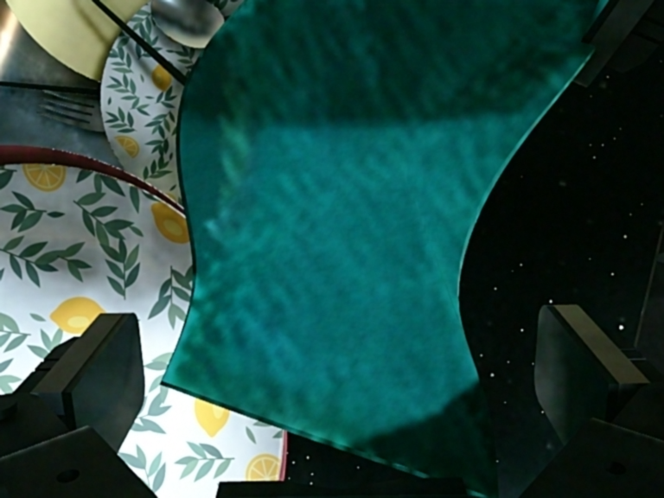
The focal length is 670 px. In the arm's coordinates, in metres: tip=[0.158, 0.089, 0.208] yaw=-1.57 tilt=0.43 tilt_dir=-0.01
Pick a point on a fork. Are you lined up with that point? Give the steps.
Fork: at (94, 120)
Going straight down, the gripper lands at: (338, 340)
Offset right in the image ≈ -0.187 m
Offset up in the image ≈ 0.175 m
Image right, in the arm's axes = (cos(yaw), sin(yaw)) = (cos(-1.57), sin(-1.57)) = (0.001, -1.000)
Image up, in the arm's axes = (-sin(yaw), cos(yaw)) = (1.000, 0.001)
Move = offset right × image right + offset up × image up = -0.187 × (0.001, -1.000) + 0.175 × (1.000, 0.001) = (0.175, 0.187) m
New position = tip + move = (0.158, 0.089) + (0.175, 0.187) = (0.333, 0.276) m
Length of the move = √(0.175² + 0.187²) = 0.256 m
Lined up (within 0.02 m)? 0.256 ≥ 0.02, so no
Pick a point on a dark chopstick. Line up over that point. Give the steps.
Dark chopstick: at (129, 30)
Going straight down, the gripper lands at: (338, 340)
Offset right in the image ≈ -0.152 m
Offset up in the image ≈ 0.234 m
Image right, in the arm's axes = (cos(yaw), sin(yaw)) = (cos(-1.57), sin(-1.57)) = (0.001, -1.000)
Image up, in the arm's axes = (-sin(yaw), cos(yaw)) = (1.000, 0.001)
Move = offset right × image right + offset up × image up = -0.152 × (0.001, -1.000) + 0.234 × (1.000, 0.001) = (0.234, 0.152) m
New position = tip + move = (0.158, 0.089) + (0.234, 0.152) = (0.392, 0.241) m
Length of the move = √(0.234² + 0.152²) = 0.279 m
Lined up already (within 0.02 m)? 0.279 ≥ 0.02, so no
